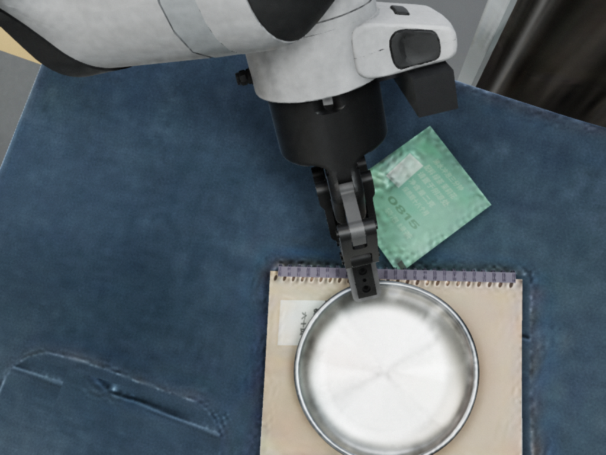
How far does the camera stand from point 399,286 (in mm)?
581

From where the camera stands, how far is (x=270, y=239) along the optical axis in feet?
2.07

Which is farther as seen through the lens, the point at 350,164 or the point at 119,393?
the point at 119,393

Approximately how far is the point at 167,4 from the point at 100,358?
1.162 feet

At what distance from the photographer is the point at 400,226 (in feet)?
2.04

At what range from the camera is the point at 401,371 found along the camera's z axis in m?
0.59

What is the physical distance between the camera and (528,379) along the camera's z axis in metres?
0.60

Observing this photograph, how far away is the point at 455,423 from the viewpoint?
57.4 centimetres

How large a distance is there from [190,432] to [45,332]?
146 millimetres

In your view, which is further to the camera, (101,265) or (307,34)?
(101,265)

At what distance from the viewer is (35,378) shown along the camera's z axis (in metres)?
0.62

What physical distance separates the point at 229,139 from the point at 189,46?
0.27 metres

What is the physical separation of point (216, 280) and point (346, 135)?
0.20 metres

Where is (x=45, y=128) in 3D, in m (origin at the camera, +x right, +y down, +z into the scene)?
(-0.222, -0.085, 0.661)

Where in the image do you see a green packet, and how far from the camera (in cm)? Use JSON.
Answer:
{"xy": [439, 192], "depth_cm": 62.3}

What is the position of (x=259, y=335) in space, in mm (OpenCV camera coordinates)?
(-35, 87, 620)

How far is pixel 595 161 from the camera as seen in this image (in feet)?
2.05

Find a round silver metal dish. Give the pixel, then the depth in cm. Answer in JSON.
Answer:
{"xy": [399, 380], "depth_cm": 58.7}
